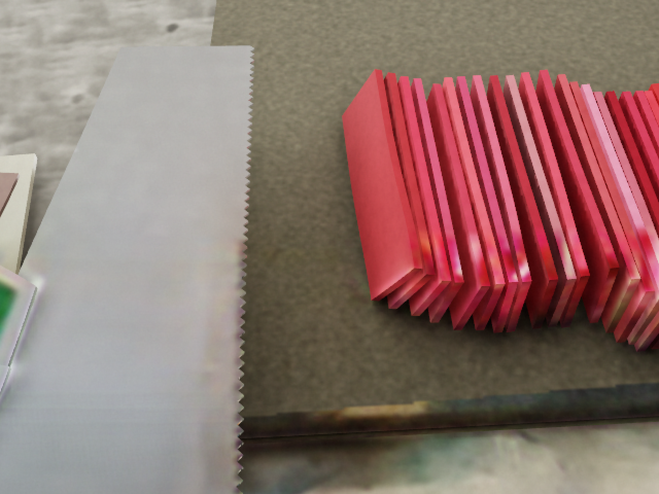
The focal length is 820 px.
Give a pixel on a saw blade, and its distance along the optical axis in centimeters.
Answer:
(126, 387), 24.3 centimeters

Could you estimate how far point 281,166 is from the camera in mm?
347

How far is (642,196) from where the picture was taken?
0.941ft

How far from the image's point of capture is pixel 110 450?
9.13 inches

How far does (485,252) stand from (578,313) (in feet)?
0.169

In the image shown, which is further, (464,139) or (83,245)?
(464,139)

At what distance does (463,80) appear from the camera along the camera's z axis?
12.59 inches

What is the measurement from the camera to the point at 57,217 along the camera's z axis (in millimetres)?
278

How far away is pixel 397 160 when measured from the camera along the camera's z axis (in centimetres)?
29.9

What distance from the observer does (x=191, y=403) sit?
0.240 metres

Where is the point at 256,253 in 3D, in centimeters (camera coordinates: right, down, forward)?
(-2.8, 0.3, 32.1)

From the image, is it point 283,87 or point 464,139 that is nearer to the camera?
point 464,139

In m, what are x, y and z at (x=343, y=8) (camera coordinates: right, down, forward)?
(0.007, -0.117, 0.404)

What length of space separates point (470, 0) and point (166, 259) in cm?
22.2

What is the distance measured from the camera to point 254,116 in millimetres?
363

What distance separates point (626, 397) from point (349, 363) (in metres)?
0.096

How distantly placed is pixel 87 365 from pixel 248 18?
0.216 meters

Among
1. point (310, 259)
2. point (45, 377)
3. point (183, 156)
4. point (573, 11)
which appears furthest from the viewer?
point (573, 11)
